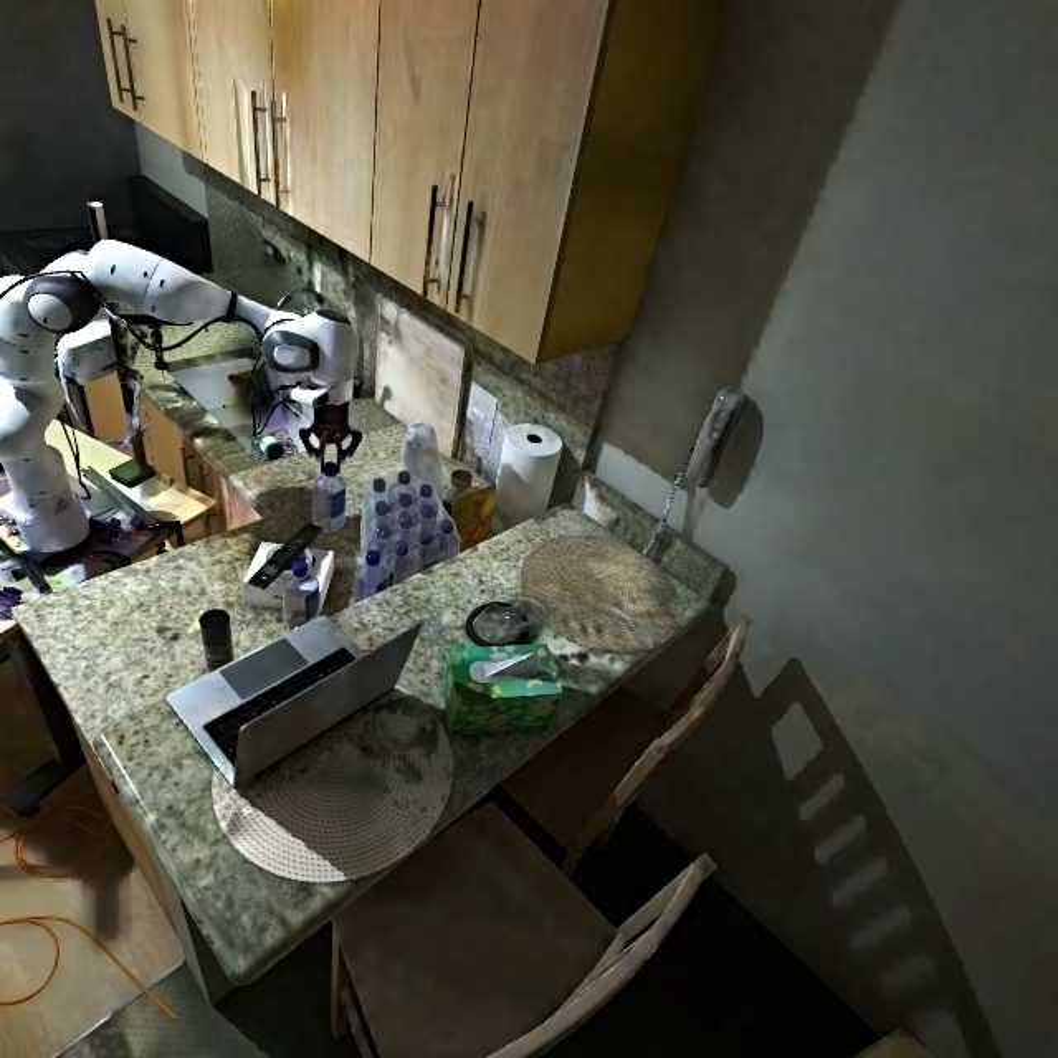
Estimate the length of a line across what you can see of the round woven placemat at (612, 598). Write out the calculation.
Actual size ≈ 37.7 cm
Endpoints: (522, 568), (681, 621)
Size in the image = √((681 − 522)² + (621 − 568)²) = 168 px
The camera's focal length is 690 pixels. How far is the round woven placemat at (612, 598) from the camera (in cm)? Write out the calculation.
Depth = focal length × actual size ÷ size in the image = 690 × 37.7 ÷ 168 = 154.8 cm
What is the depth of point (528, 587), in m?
1.542
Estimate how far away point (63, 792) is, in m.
1.960
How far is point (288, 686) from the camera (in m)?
1.213
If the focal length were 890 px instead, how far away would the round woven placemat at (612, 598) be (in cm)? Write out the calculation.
Depth = focal length × actual size ÷ size in the image = 890 × 37.7 ÷ 168 = 199.7 cm
